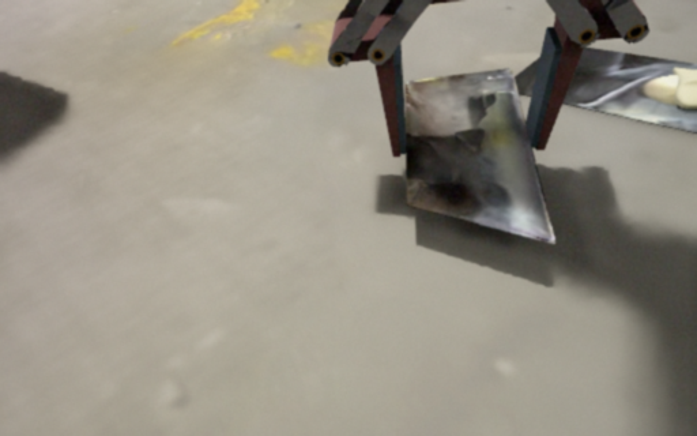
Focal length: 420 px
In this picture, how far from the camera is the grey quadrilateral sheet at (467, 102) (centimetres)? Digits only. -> 26.1
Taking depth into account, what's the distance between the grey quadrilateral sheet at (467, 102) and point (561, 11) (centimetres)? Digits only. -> 9.6
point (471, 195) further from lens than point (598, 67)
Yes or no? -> No
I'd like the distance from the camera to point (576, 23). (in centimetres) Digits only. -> 17.0
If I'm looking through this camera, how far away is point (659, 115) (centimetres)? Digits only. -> 26.6
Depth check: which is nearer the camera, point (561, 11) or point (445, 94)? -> point (561, 11)
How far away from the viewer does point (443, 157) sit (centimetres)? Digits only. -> 23.5
